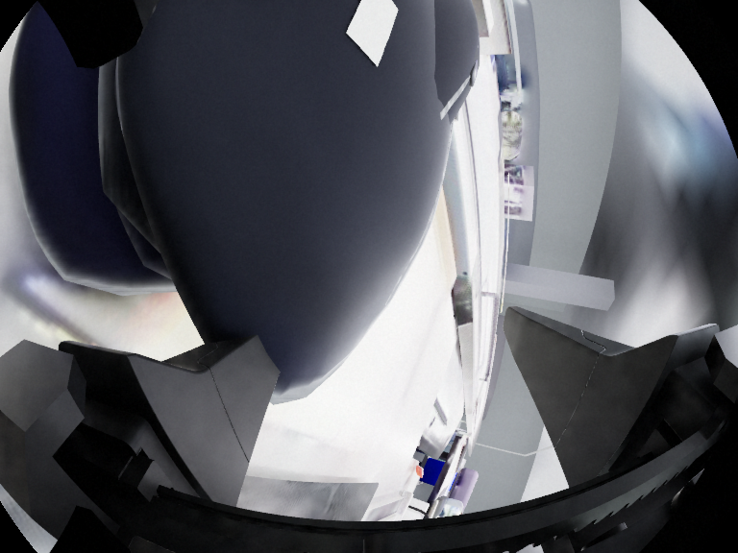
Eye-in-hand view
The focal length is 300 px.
> Of the two, the point at 420,526 and the point at 465,6, which is closest to the camera?
The closer one is the point at 420,526.
> I need to know which is nearer the camera, the point at 259,508 or the point at 255,357.
It's the point at 255,357.
> How far does the camera sit from the point at 98,214?
Maybe 7.0 centimeters.
> What's the straight distance from the point at 259,508 over to the point at 238,81?
They're about 23.3 centimeters apart.
> Let me know whether the point at 222,426 is farther from the camera than 10 centimeters.
no
> How far do you reckon the point at 98,214 is from the point at 255,357?
Close to 7.4 centimeters.
> If I'm looking through this camera, how far away is the point at 238,81?
Estimated at 5.2 centimeters.
